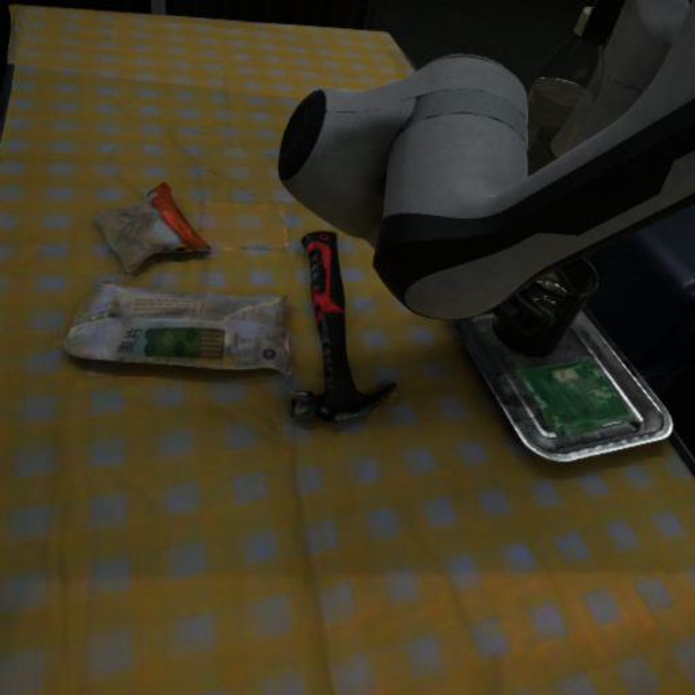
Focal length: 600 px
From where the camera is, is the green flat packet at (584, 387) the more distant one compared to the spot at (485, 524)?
yes
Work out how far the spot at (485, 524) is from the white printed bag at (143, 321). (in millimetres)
372 millimeters
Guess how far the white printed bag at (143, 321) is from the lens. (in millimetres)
584 millimeters
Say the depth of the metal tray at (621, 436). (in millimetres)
628 millimeters
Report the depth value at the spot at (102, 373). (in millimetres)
570 millimeters
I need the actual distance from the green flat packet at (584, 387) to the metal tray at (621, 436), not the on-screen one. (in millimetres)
63 millimeters
